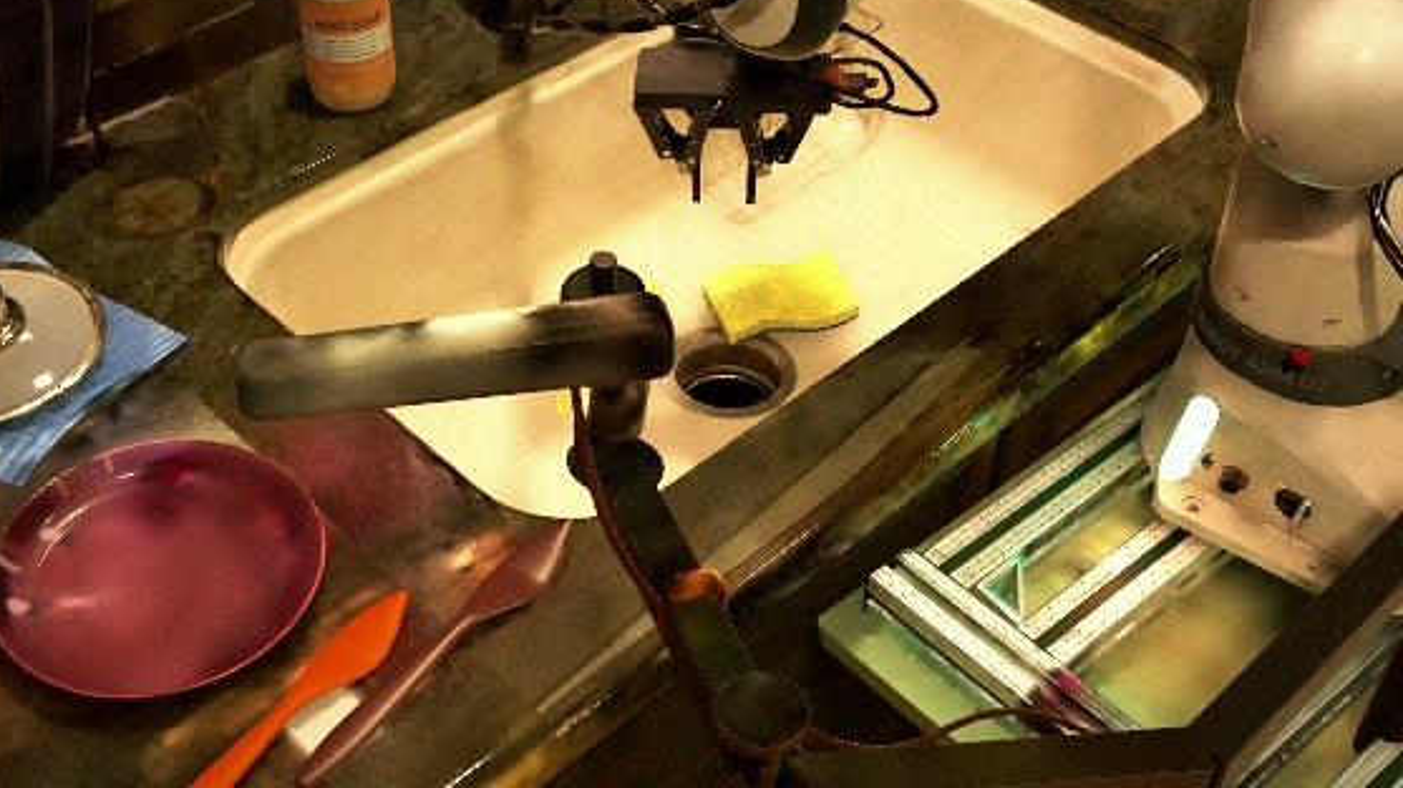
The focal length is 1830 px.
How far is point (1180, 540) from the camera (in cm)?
115.7
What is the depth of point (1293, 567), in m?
1.115
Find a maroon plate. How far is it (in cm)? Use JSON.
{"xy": [132, 562], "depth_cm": 105.9}
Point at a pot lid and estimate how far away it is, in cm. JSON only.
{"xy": [1, 356], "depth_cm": 115.8}
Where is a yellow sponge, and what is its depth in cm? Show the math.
Position in the image: (784, 288)
Edges: (710, 310), (848, 285)
Span in pixels = √((848 − 710)² + (310 − 285)²) = 140 px
True span ≈ 12.0 cm
Distance = focal length × true span / span in pixels = 1830 × 12.0 / 140 = 156.9 cm
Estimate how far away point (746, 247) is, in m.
1.625
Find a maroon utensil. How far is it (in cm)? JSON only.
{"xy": [331, 754], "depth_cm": 95.5}
